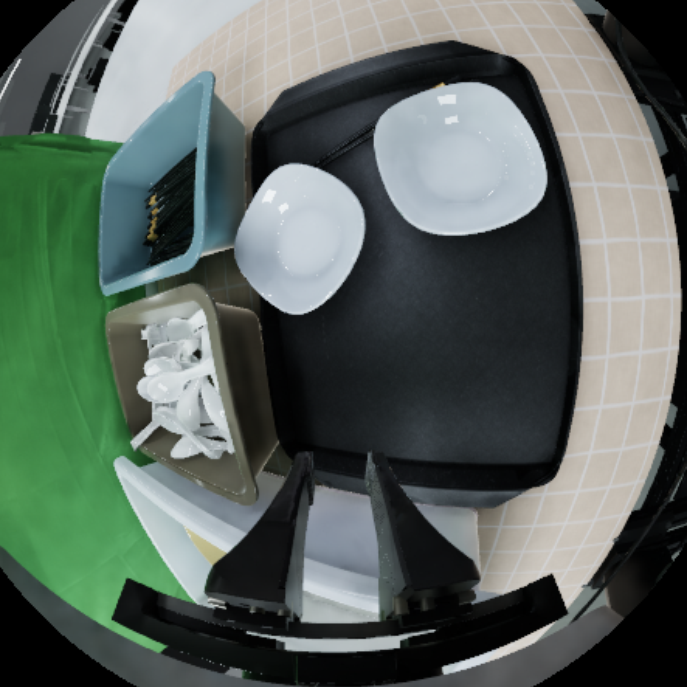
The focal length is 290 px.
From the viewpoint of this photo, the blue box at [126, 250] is 34.8 centimetres away.
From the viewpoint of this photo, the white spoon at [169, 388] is 31.5 centimetres away.
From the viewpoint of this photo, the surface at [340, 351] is 26.6 centimetres away.
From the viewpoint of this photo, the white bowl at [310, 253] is 25.4 centimetres away.
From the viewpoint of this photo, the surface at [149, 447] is 34.5 centimetres away.
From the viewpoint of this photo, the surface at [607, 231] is 14.8 centimetres away.
